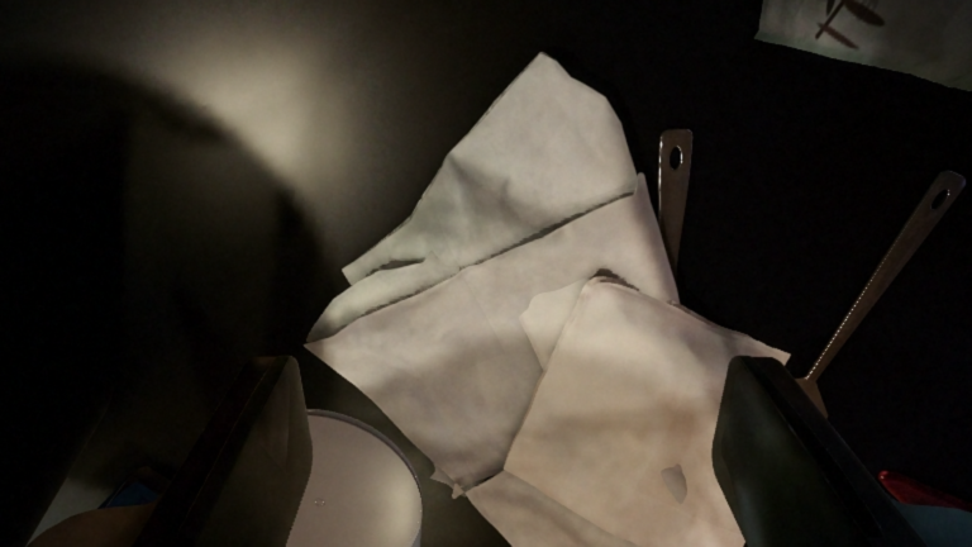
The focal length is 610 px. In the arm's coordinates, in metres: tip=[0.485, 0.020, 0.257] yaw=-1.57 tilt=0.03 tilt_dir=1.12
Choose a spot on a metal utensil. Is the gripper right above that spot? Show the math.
Metal utensil: at (670, 227)
Spot straight below the gripper: (506, 109)
Error right in the image ~ 0.103 m
Error up in the image ~ -0.072 m
Image right, in the arm's axes = (cos(yaw), sin(yaw)) = (cos(-1.57), sin(-1.57)) = (0.001, -1.000)
Image up, in the arm's axes = (-sin(yaw), cos(yaw)) = (1.000, 0.001)
Move = error right * image right + error up * image up = 0.103 * (0.001, -1.000) + (-0.072) * (1.000, 0.001) = (-0.072, -0.103) m
Goal = tip + move = (0.485, 0.020) + (-0.072, -0.103) = (0.413, -0.083) m
Distance to move = sqrt((-0.072)**2 + (-0.103)**2) = 0.126 m
Lined up (within 0.02 m)? 0.126 >= 0.02, so no
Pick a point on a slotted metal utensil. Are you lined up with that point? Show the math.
Slotted metal utensil: at (908, 243)
Spot straight below the gripper: (506, 109)
Error right in the image ~ 0.251 m
Error up in the image ~ -0.082 m
Image right, in the arm's axes = (cos(yaw), sin(yaw)) = (cos(-1.57), sin(-1.57)) = (0.001, -1.000)
Image up, in the arm's axes = (-sin(yaw), cos(yaw)) = (1.000, 0.001)
Move = error right * image right + error up * image up = 0.251 * (0.001, -1.000) + (-0.082) * (1.000, 0.001) = (-0.082, -0.251) m
Goal = tip + move = (0.485, 0.020) + (-0.082, -0.251) = (0.403, -0.231) m
Distance to move = sqrt((-0.082)**2 + (-0.251)**2) = 0.264 m
Lined up (within 0.02 m)? 0.264 >= 0.02, so no
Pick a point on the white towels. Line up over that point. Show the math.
White towels: at (556, 196)
Spot straight below the gripper: (506, 109)
Error right in the image ~ 0.031 m
Error up in the image ~ -0.051 m
Image right, in the arm's axes = (cos(yaw), sin(yaw)) = (cos(-1.57), sin(-1.57)) = (0.001, -1.000)
Image up, in the arm's axes = (-sin(yaw), cos(yaw)) = (1.000, 0.001)
Move = error right * image right + error up * image up = 0.031 * (0.001, -1.000) + (-0.051) * (1.000, 0.001) = (-0.051, -0.031) m
Goal = tip + move = (0.485, 0.020) + (-0.051, -0.031) = (0.434, -0.011) m
Distance to move = sqrt((-0.051)**2 + (-0.031)**2) = 0.060 m
Lined up before moving (within 0.02 m)? 0.060 >= 0.02, so no
